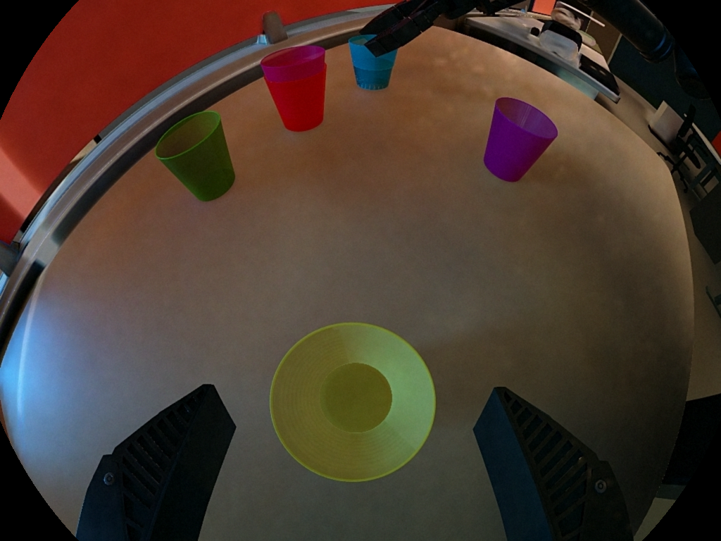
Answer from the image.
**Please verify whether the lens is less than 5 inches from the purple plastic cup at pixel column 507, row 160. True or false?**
False

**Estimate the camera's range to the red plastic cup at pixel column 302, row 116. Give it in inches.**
11 inches

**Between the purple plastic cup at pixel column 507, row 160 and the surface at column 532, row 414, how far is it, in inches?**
11 inches

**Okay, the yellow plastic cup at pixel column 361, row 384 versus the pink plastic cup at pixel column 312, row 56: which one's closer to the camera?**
The yellow plastic cup

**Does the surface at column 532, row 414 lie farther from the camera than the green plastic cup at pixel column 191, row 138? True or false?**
False

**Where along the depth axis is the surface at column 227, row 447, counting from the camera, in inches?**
3 inches

